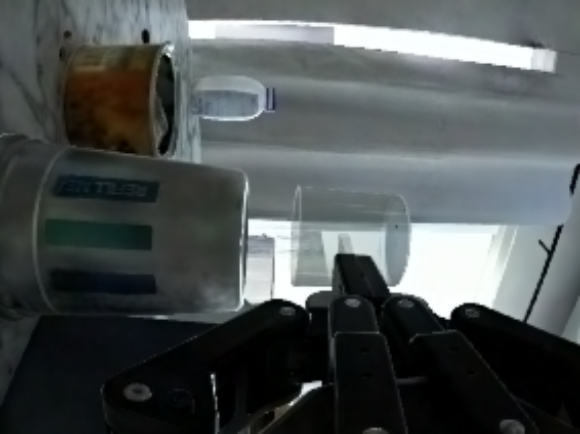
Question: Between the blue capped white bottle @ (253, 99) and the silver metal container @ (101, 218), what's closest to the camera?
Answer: The silver metal container.

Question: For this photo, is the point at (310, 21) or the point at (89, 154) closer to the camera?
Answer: The point at (89, 154).

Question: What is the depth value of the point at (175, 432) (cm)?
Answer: Approx. 7.6 centimeters.

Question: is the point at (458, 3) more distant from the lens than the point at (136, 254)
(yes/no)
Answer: Yes.

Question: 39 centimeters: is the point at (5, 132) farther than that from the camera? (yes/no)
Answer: No.

